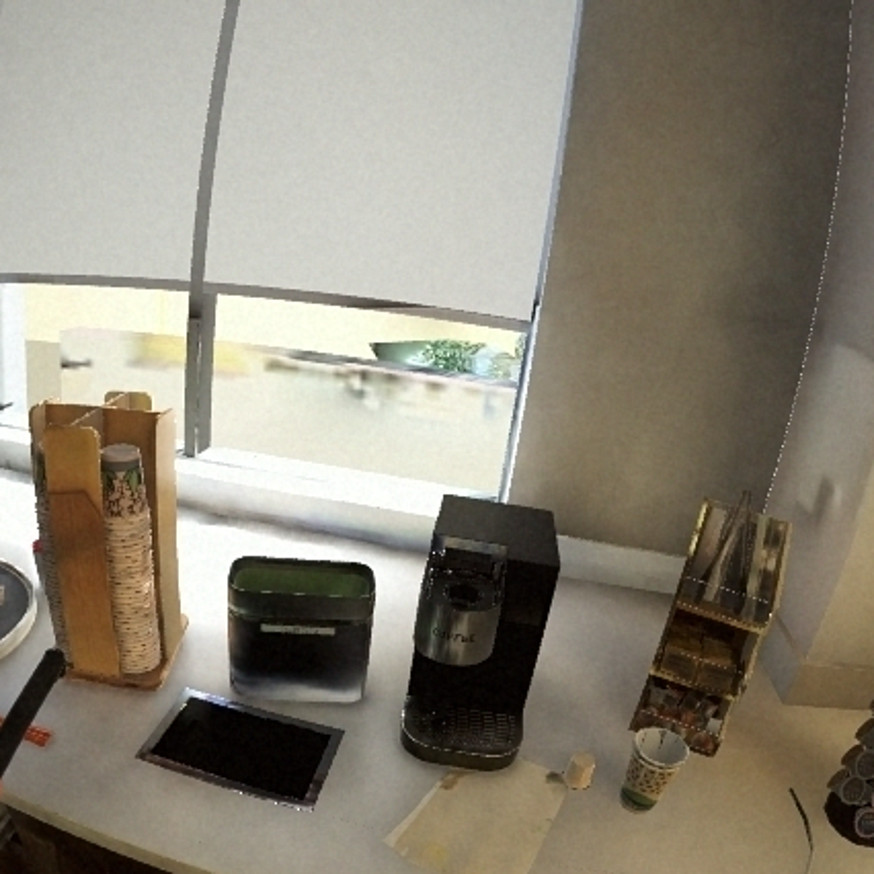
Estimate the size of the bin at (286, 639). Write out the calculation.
Physical span ≈ 24.6 cm
Opposite edges: (301, 558), (301, 701)
Span in the image = 701 - 558 = 143 px
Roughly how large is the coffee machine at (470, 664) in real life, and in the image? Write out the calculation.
Physical span ≈ 45.2 cm
Opposite edges: (449, 764), (506, 503)
Span in the image = √((506 - 449)² + (764 - 503)²) = 267 px
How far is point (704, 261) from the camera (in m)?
1.342
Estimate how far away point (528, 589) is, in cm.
97.1
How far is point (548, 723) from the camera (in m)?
1.090
